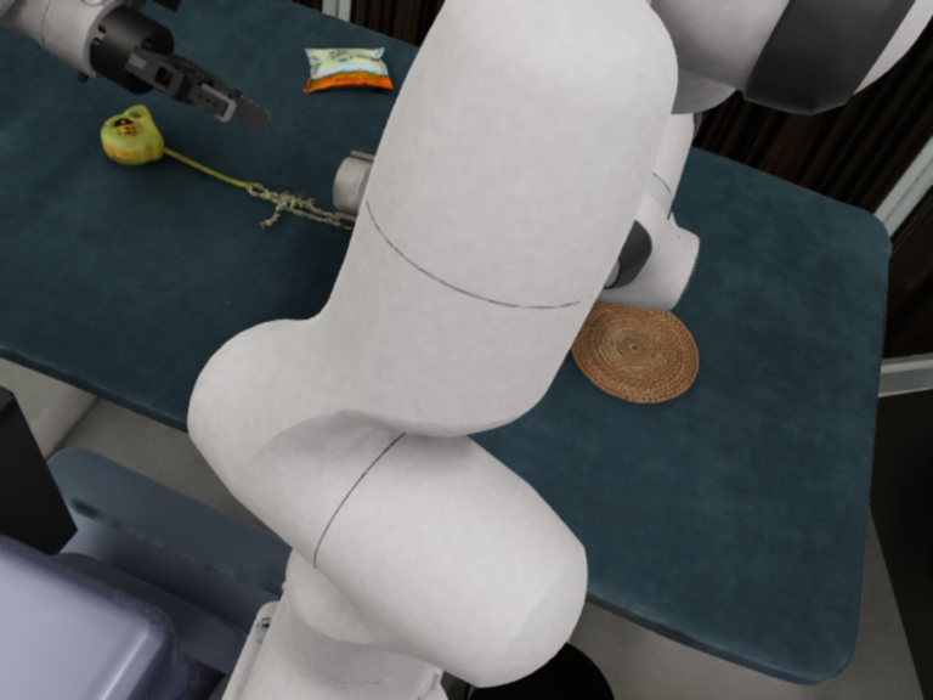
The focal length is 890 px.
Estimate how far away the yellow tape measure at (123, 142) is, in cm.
106.5
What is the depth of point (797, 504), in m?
0.949
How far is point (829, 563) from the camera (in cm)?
91.3
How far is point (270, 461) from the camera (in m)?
0.458
